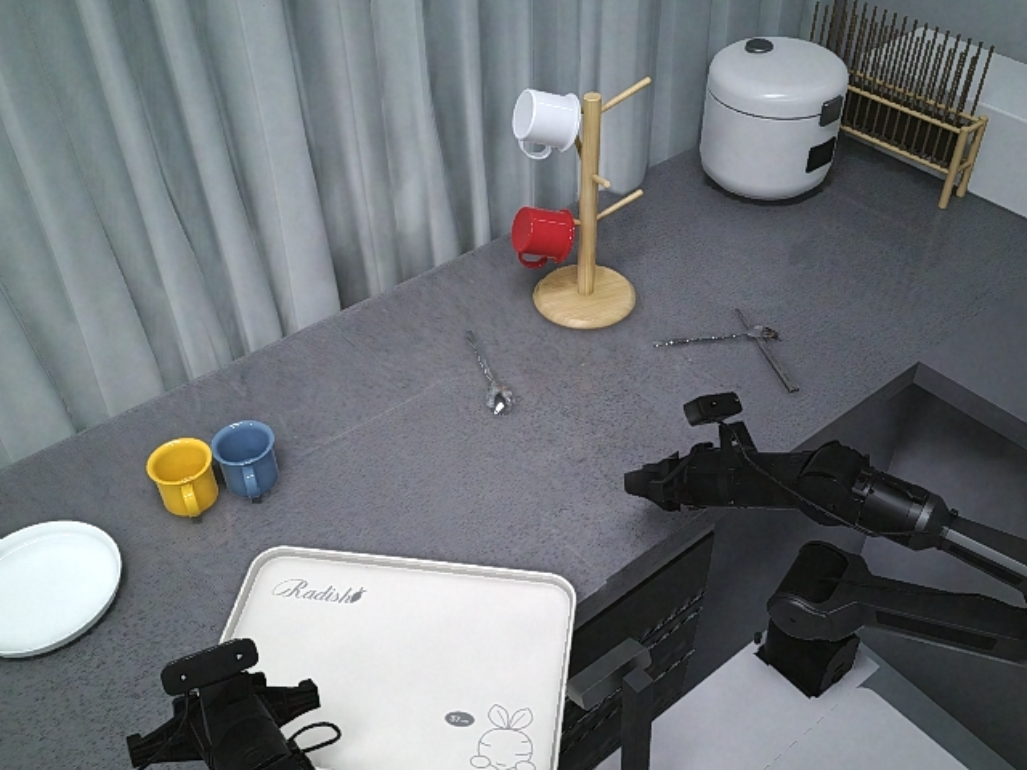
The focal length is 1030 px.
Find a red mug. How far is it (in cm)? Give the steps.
Pixel: (556, 235)
Edge pixels: (512, 237), (574, 237)
Apparent span = 574 − 512 = 62 px
True span ≈ 8.8 cm
Distance = focal length × true span ÷ apparent span = 1030 × 8.8 ÷ 62 = 146.2 cm
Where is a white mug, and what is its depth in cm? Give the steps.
Pixel: (554, 130)
Edge pixels: (512, 122), (578, 128)
Apparent span = √((578 − 512)² + (128 − 122)²) = 66 px
True span ≈ 9.0 cm
Distance = focal length × true span ÷ apparent span = 1030 × 9.0 ÷ 66 = 140.5 cm
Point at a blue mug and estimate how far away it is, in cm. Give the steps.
Pixel: (247, 451)
Edge pixels: (233, 423), (265, 492)
Apparent span = √((265 − 233)² + (492 − 423)²) = 76 px
True span ≈ 9.4 cm
Distance = focal length × true span ÷ apparent span = 1030 × 9.4 ÷ 76 = 127.4 cm
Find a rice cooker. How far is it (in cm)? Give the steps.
Pixel: (756, 156)
Edge pixels: (763, 198), (783, 37)
Apparent span = √((783 − 763)² + (198 − 37)²) = 162 px
True span ≈ 26.5 cm
Distance = focal length × true span ÷ apparent span = 1030 × 26.5 ÷ 162 = 168.5 cm
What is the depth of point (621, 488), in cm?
126.2
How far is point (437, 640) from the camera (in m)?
1.104
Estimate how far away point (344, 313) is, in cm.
153.0
